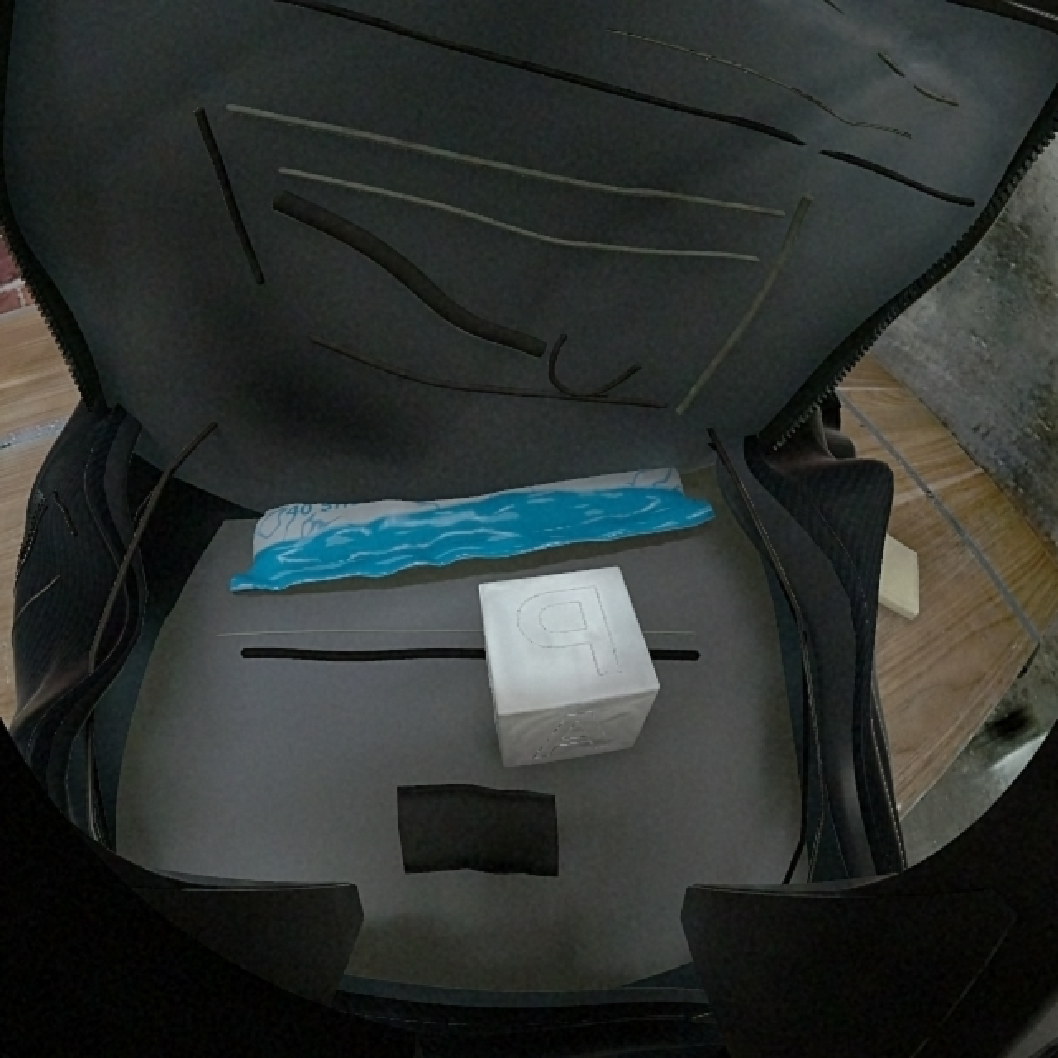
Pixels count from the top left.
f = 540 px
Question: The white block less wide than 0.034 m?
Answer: no

